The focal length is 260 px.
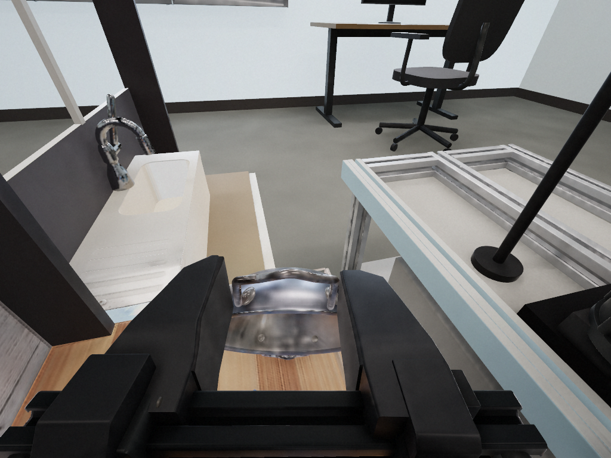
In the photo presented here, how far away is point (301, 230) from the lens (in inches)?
46.66

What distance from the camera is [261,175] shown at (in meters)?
1.59

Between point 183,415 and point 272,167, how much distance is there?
168.9 centimetres

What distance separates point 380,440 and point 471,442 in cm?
1.5

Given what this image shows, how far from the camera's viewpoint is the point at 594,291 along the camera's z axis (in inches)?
10.64

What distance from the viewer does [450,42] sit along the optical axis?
143.8 centimetres

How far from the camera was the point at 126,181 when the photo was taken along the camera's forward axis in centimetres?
38.6

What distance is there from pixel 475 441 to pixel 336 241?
1092 mm

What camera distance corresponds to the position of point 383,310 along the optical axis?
67 mm

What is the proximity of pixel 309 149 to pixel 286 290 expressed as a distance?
1901 millimetres

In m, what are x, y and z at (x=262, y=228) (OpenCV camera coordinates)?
(-0.078, -0.002, 0.485)

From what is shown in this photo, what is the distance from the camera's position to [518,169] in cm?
59.0

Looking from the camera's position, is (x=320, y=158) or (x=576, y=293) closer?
(x=576, y=293)

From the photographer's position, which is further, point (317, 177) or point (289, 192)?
point (317, 177)

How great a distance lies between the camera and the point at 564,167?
0.27 m

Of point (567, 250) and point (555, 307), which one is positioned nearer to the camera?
point (555, 307)

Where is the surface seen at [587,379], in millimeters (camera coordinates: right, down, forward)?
(230, 123, 216)

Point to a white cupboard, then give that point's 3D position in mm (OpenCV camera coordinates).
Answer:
[264, 235], at (-72, 11, 469)
